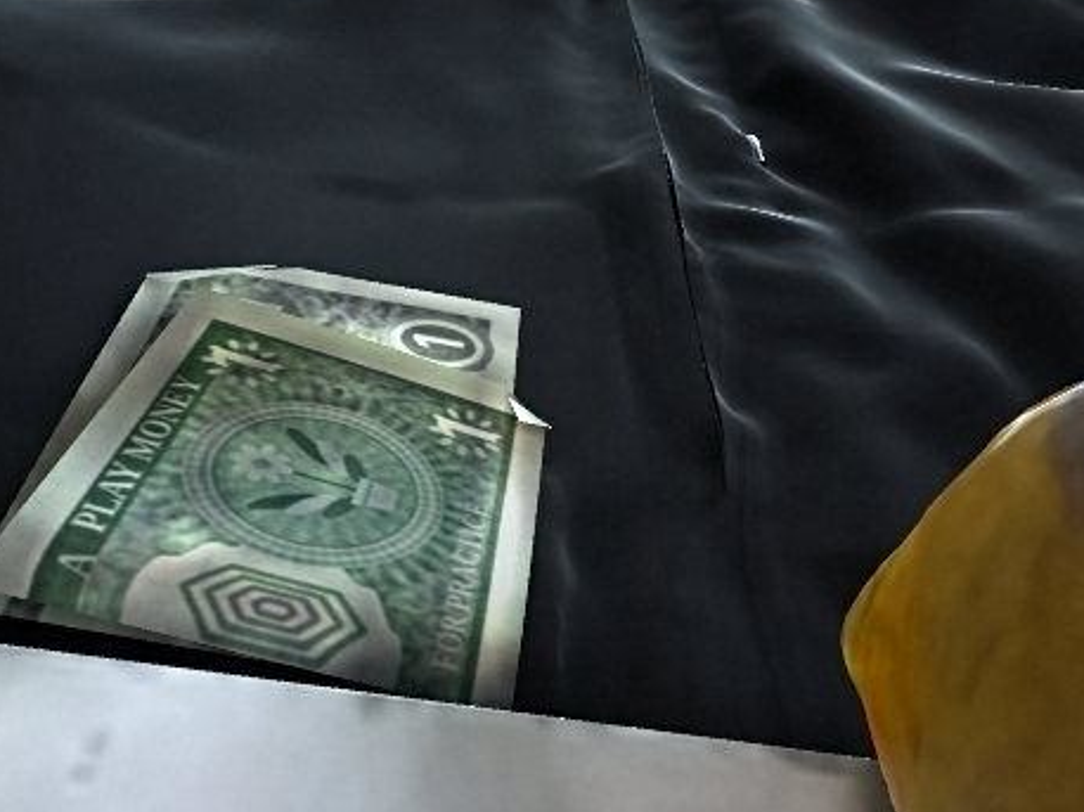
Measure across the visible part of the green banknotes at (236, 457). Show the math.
Physical size ≈ 6.7 cm
Opposite edges: (59, 422), (534, 516)
Size in the image = √((534 − 59)² + (516 − 422)²) = 484 px
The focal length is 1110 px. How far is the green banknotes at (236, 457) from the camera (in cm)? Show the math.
Depth = focal length × physical size ÷ size in the image = 1110 × 6.7 ÷ 484 = 15.4 cm
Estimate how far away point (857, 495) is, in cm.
18.3
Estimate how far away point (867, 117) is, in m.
0.271
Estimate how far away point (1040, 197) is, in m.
0.253
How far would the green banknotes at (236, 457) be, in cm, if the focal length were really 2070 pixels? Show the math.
Depth = focal length × physical size ÷ size in the image = 2070 × 6.7 ÷ 484 = 28.7 cm
